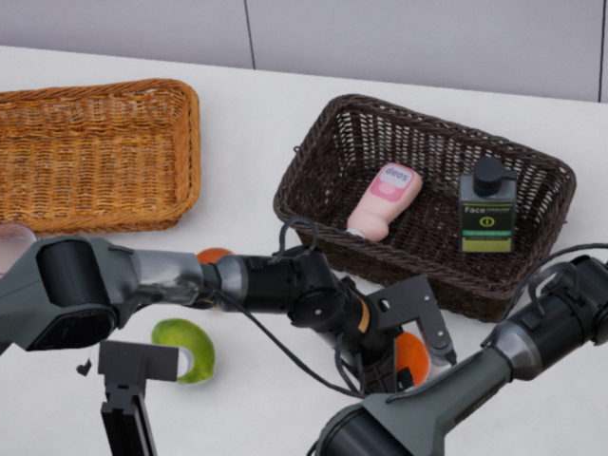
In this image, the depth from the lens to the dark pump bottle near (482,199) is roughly 2.73 metres.
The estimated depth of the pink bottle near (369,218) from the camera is 2.81 metres.
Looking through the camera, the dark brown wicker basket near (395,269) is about 2.75 metres away.
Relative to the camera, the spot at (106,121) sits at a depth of 2.95 metres.
